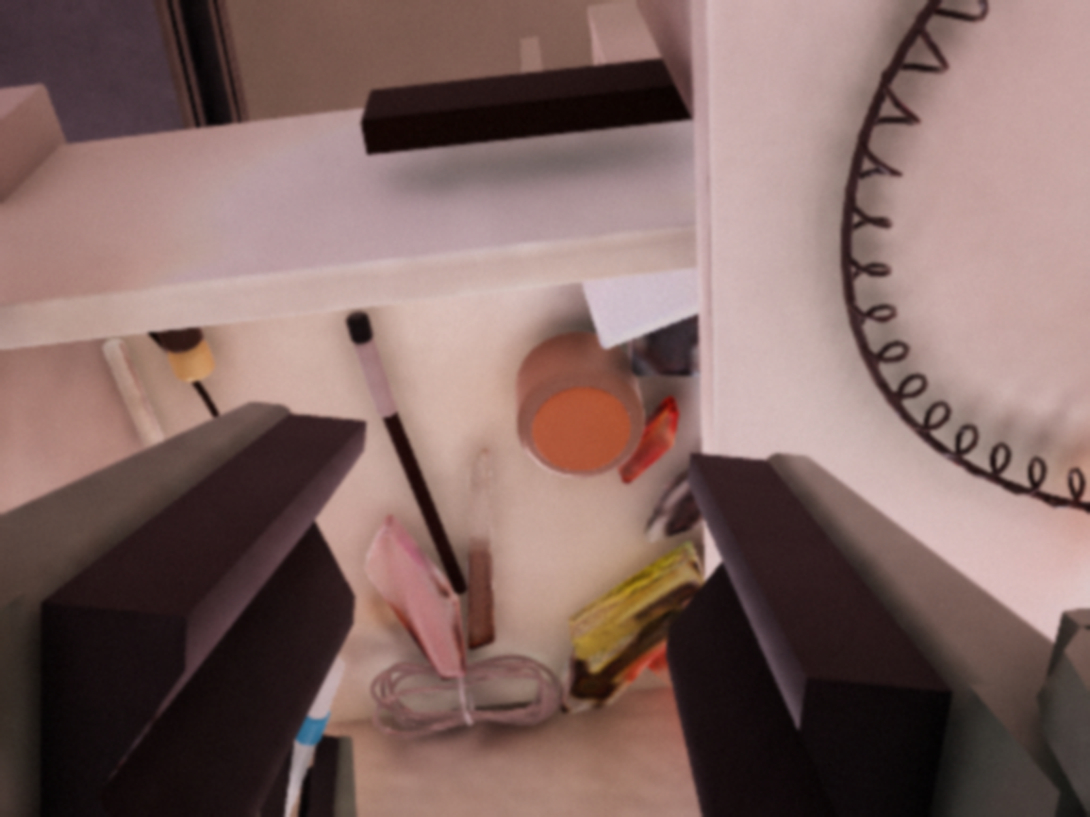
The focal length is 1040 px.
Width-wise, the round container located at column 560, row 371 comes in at 41 mm.
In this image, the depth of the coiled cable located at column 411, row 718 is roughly 453 mm.
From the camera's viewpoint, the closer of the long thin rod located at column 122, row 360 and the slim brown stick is the long thin rod.
